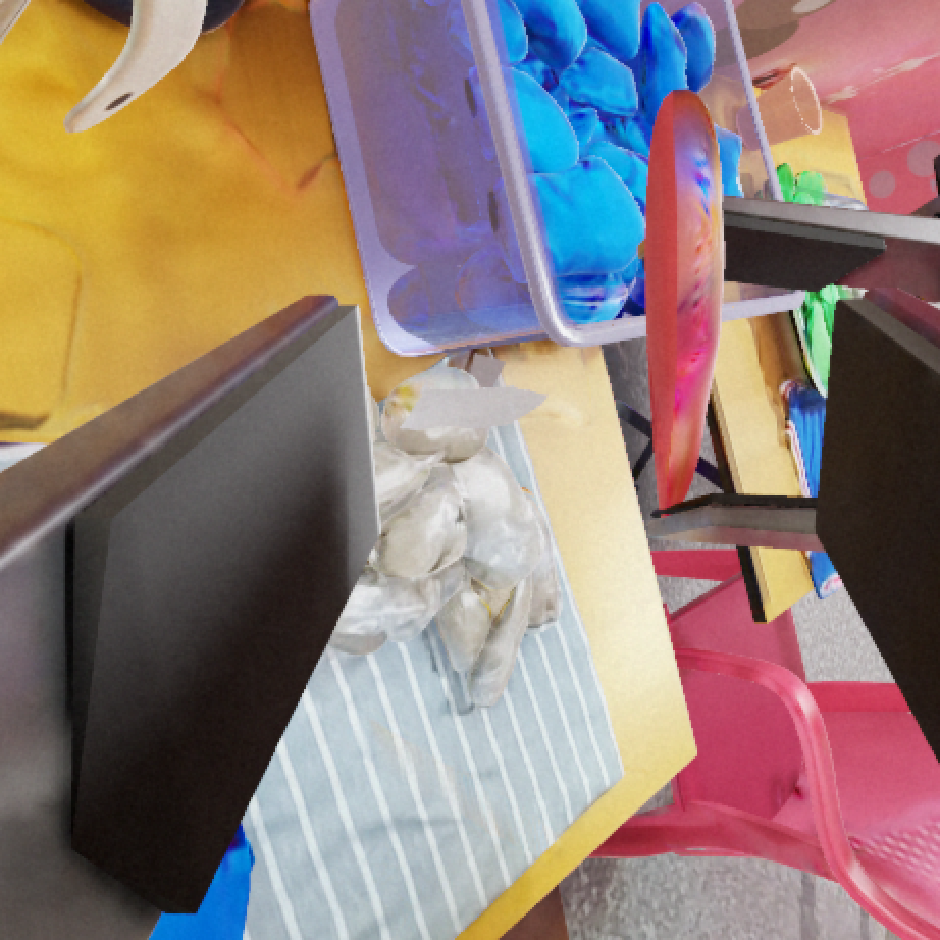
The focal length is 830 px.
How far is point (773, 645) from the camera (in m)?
1.23
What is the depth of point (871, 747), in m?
1.20
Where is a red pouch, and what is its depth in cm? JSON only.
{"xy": [694, 262], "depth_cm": 13.9}
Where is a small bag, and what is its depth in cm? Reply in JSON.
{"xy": [510, 635], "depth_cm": 47.6}
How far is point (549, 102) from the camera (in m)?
0.42
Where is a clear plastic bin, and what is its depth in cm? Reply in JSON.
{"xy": [449, 229], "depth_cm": 41.6}
